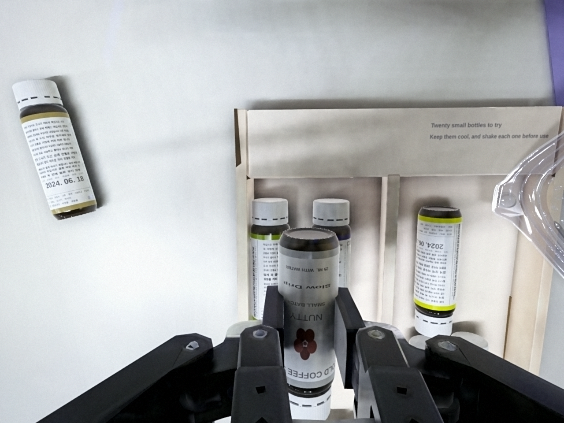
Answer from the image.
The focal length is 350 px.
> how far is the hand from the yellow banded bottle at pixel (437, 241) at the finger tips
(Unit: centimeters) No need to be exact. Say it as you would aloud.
ten centimetres
